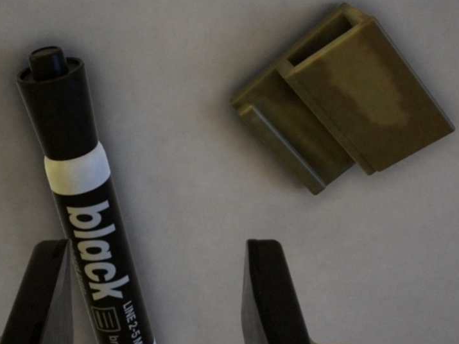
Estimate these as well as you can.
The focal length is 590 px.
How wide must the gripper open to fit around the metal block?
About 0.044 m
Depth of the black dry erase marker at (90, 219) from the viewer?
About 0.163 m
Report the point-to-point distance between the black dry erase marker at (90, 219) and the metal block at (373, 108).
About 0.083 m
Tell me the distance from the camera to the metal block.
About 0.159 m
